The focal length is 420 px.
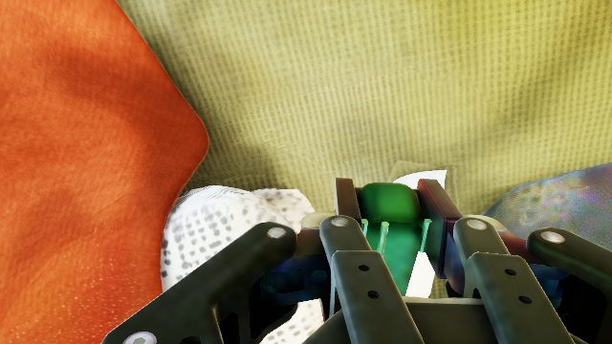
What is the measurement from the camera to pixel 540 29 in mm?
334

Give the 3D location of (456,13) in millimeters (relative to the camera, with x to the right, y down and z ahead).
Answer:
(115, -121, 324)

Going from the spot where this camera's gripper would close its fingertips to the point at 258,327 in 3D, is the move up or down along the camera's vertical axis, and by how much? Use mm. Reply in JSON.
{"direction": "down", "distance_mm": 31}

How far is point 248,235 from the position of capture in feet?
0.378

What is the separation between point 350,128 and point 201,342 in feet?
0.998

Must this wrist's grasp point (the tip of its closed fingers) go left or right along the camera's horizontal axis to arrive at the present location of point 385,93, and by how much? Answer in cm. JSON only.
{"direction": "right", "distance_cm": 3.6}

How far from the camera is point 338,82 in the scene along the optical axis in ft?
1.148

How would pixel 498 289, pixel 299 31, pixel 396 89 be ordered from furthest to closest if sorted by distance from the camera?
pixel 396 89 → pixel 299 31 → pixel 498 289

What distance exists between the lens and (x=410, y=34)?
33.1 centimetres

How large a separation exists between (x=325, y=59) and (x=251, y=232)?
0.248 meters

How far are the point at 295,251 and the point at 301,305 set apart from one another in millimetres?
201

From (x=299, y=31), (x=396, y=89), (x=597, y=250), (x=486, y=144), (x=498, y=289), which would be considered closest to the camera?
(x=498, y=289)

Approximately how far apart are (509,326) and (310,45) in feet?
0.941

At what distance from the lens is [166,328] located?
0.268 feet

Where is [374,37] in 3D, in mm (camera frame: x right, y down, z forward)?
(53, -105, 331)

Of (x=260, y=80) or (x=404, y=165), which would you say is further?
(x=404, y=165)

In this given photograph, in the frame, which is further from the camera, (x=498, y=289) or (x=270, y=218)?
(x=270, y=218)

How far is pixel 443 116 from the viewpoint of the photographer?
0.370 metres

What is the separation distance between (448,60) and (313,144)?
132 mm

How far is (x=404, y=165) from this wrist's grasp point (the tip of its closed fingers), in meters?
0.233

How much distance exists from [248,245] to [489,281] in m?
0.058

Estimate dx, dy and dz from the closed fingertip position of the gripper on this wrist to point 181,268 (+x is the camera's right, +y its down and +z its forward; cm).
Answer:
(-11.6, 5.5, 12.0)

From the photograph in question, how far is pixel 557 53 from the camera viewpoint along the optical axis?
34.5cm

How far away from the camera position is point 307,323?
0.309 meters

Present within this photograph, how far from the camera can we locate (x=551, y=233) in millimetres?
117

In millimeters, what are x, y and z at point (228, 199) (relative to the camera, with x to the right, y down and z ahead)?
(-53, 19, 291)

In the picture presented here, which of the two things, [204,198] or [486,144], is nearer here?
[204,198]
